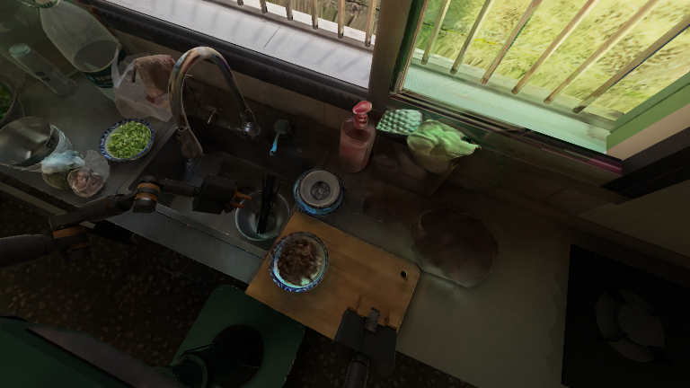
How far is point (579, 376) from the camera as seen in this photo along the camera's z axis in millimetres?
746

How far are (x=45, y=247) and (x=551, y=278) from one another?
146.9 centimetres

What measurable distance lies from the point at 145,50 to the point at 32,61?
358 mm

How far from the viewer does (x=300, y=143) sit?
102.0 centimetres

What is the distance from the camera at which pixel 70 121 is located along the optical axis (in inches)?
40.19

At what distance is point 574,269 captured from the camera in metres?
0.86

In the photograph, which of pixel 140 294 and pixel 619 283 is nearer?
pixel 619 283

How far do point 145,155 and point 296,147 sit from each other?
548 millimetres

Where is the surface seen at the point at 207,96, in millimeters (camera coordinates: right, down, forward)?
(-566, -402, 1094)

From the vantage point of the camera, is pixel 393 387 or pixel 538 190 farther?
pixel 393 387

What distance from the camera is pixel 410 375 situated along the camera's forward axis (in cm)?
141.0

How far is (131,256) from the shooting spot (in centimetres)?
159.3

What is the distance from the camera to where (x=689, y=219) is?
0.72 metres

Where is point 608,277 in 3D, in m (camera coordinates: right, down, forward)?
(0.854, 0.269, 0.859)

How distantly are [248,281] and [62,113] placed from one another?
40.01 inches

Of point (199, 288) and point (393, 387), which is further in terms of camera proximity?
point (199, 288)

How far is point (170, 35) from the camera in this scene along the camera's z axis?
3.011ft
